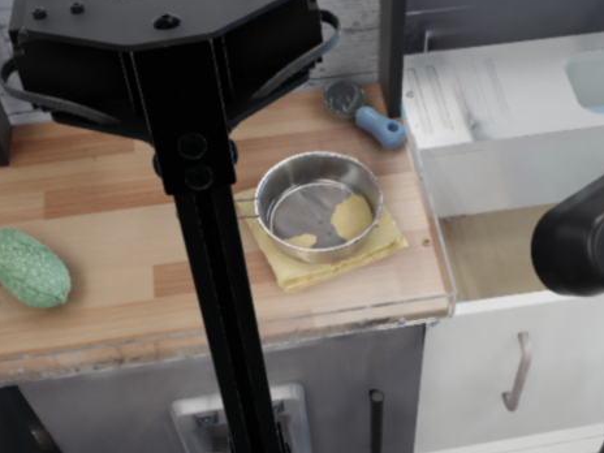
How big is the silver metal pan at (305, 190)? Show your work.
Actual span: about 9.8 cm
Edge pixels: (271, 168), (365, 243)
Span in the image = sqrt((365 - 271)^2 + (243 - 168)^2) = 120 px
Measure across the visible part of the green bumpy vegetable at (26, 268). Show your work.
Actual span: about 4.2 cm
Edge pixels: (9, 292), (44, 245)
Span in the image = sqrt((44 - 9)^2 + (292 - 245)^2) = 59 px
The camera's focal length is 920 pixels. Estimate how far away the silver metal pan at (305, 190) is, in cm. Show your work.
Distance = focal length * actual span / span in the image = 920 * 9.8 / 120 = 75.1 cm
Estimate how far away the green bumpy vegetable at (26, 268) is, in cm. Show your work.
Distance = focal length * actual span / span in the image = 920 * 4.2 / 59 = 65.5 cm
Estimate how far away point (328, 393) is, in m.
0.81
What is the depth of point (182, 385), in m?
0.76
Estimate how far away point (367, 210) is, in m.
0.73
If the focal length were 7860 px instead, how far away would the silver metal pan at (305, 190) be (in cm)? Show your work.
Distance = focal length * actual span / span in the image = 7860 * 9.8 / 120 = 641.9 cm
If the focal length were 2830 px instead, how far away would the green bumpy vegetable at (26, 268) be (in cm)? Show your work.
Distance = focal length * actual span / span in the image = 2830 * 4.2 / 59 = 201.5 cm
